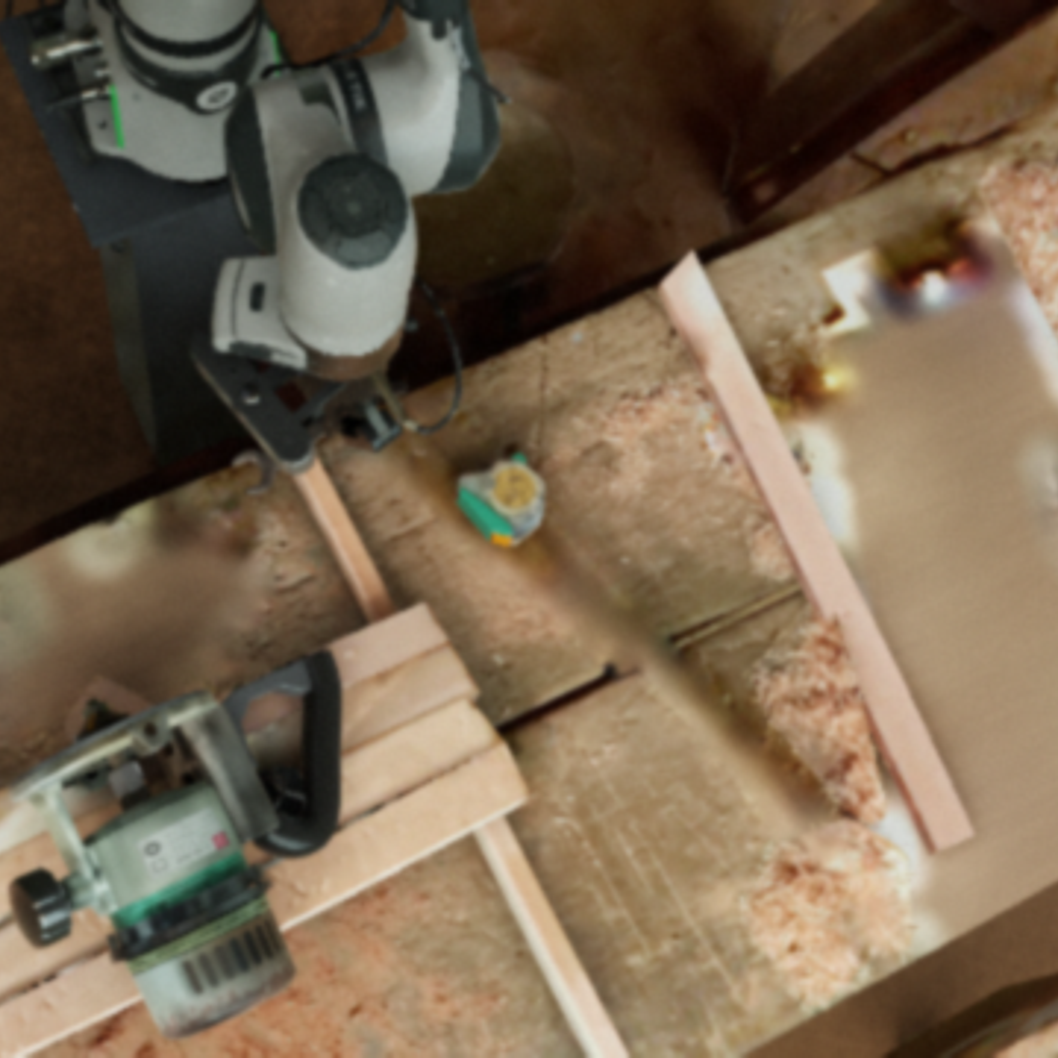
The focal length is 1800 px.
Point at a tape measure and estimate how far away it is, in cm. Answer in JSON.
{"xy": [504, 495], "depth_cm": 146.8}
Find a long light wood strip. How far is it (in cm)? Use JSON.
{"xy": [521, 889], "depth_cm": 136.3}
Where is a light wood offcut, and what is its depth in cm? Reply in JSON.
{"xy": [421, 827], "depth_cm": 134.1}
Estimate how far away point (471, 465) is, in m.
1.510
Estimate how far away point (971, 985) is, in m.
2.093
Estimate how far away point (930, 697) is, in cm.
147.3
